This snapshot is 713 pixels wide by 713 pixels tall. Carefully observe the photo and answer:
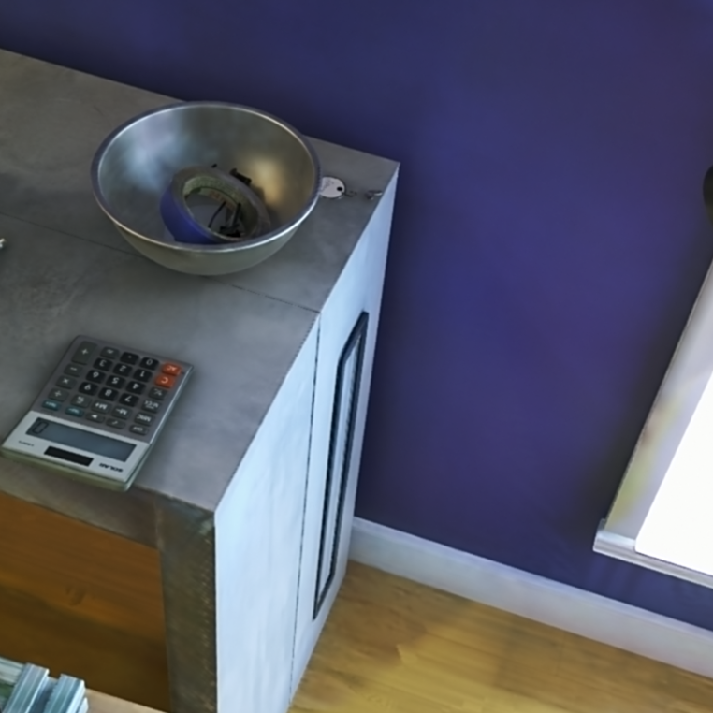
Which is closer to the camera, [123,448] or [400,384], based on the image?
[123,448]

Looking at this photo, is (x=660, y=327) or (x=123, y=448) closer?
(x=123, y=448)

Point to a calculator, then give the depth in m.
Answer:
(112, 388), 0.952 m

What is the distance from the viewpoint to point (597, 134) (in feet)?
3.714

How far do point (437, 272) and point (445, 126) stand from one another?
0.195 meters

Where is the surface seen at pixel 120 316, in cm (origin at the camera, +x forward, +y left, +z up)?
(102.3, 20.0, 3.4)

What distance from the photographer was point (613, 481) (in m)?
1.480

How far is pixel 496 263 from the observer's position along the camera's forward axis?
1286 millimetres

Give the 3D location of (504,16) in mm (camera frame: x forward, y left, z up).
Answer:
(1073, -131, 301)

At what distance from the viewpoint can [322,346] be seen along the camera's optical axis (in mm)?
1101

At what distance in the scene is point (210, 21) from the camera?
46.25 inches

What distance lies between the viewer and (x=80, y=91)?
122.4 centimetres

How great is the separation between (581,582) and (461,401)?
14.15 inches

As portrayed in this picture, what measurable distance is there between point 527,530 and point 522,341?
351 millimetres

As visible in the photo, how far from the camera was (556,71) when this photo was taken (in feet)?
3.600

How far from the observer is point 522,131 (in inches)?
45.49

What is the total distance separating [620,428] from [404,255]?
1.078 feet

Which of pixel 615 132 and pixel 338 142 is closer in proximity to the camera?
pixel 615 132
